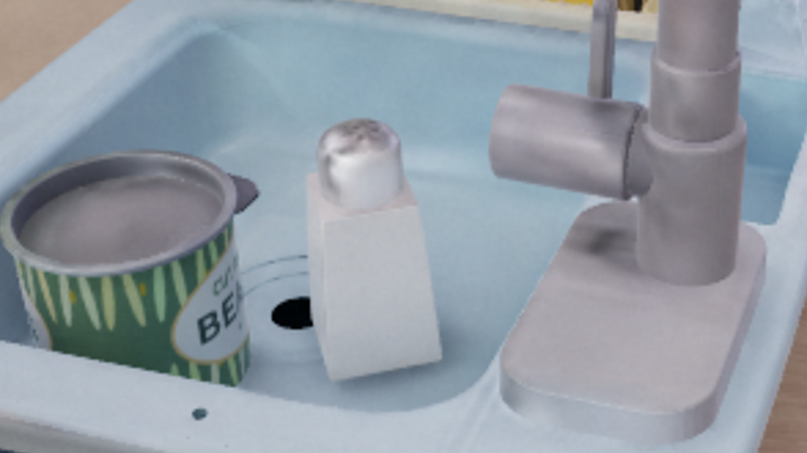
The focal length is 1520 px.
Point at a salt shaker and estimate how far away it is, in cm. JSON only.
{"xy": [355, 275], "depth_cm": 44.2}
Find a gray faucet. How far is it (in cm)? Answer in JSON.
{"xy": [550, 138], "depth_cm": 38.0}
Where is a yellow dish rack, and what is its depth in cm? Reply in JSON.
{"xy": [503, 12], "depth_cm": 54.1}
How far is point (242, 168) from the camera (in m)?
0.564
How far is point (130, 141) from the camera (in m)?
0.516
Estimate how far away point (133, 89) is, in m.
0.513
